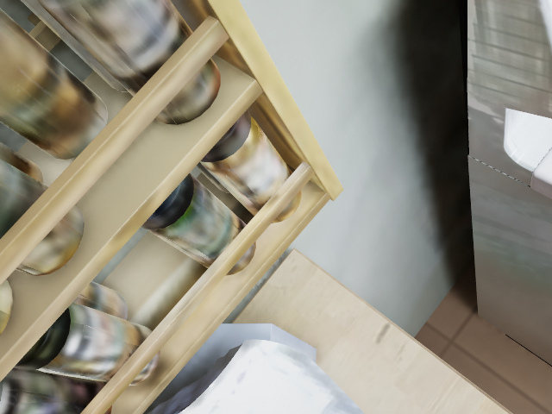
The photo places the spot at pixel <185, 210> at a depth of 27 centimetres.
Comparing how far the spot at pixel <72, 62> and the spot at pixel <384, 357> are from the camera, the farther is the spot at pixel <384, 357>.
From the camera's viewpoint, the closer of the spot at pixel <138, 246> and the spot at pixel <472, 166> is the spot at pixel <138, 246>.
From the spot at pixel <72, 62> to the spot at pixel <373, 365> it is 38 centimetres.
